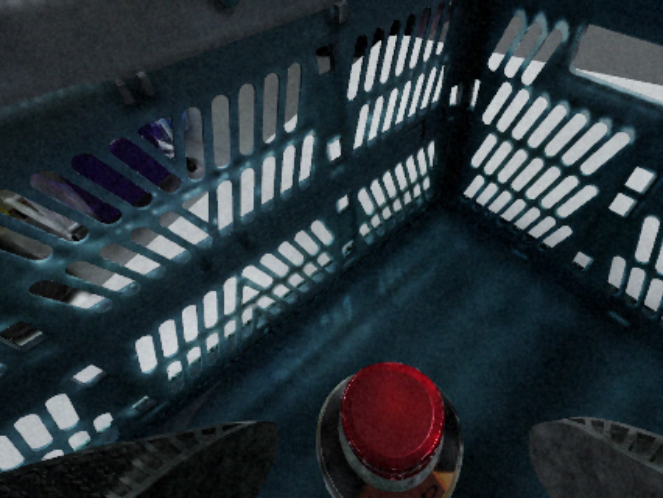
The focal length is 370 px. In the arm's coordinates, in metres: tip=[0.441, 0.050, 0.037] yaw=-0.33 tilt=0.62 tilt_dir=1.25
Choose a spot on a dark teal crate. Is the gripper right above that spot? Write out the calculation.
Dark teal crate: at (458, 288)
Where the gripper would land: (394, 456)
Offset right in the image ~ 0.062 m
Offset up in the image ~ 0.146 m
Image right, in the arm's axes = (cos(yaw), sin(yaw)) = (cos(-0.33), sin(-0.33)) = (0.946, -0.324)
Image up, in the arm's axes = (-sin(yaw), cos(yaw)) = (0.324, 0.946)
Move = offset right * image right + offset up * image up = 0.062 * (0.946, -0.324) + 0.146 * (0.324, 0.946) = (0.106, 0.118) m
Target = tip + move = (0.441, 0.050) + (0.106, 0.118) = (0.547, 0.168) m
Length of the move = sqrt(0.106**2 + 0.118**2) = 0.159 m
Lined up (within 0.02 m)? 0.159 >= 0.02, so no
